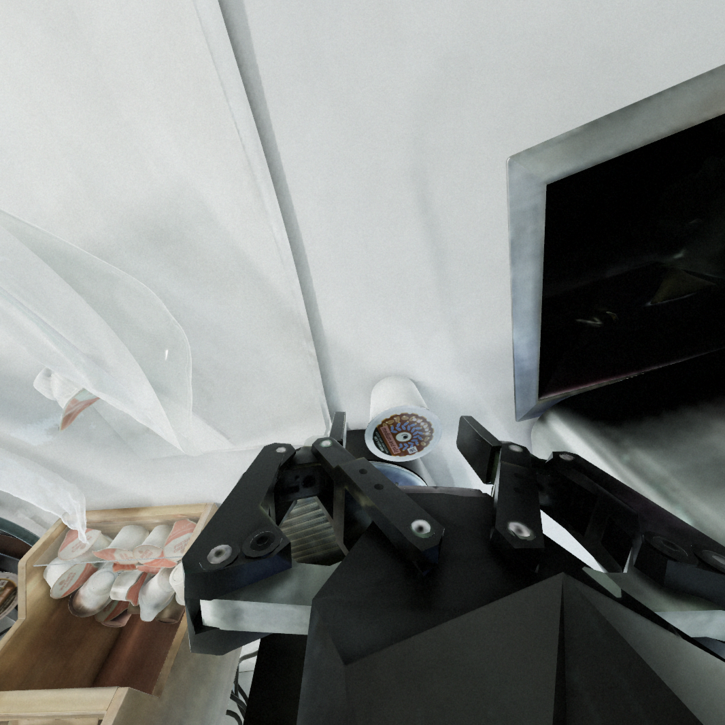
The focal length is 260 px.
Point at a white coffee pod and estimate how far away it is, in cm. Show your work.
Position in the image: (404, 432)
Opposite edges: (372, 389), (420, 456)
Apparent size = sqrt((420 - 372)**2 + (456 - 389)**2) = 82 px
Physical size ~ 5.8 cm
Distance = focal length * physical size / apparent size = 260 * 5.8 / 82 = 18.4 cm
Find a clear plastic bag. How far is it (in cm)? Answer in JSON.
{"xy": [31, 288], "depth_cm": 10.4}
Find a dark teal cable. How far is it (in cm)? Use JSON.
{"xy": [24, 534], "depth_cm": 29.2}
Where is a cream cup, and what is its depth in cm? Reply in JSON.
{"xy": [133, 583], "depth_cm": 27.4}
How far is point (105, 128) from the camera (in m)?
0.120
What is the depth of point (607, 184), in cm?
38.3
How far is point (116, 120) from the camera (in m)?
0.119
